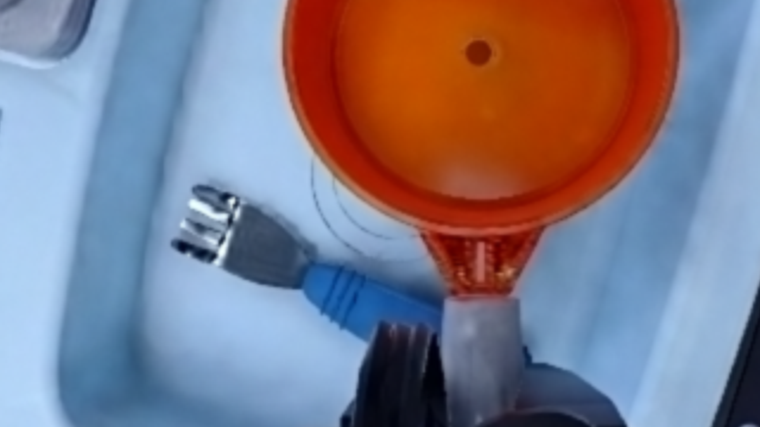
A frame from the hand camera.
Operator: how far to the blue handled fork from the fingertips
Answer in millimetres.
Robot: 85 mm
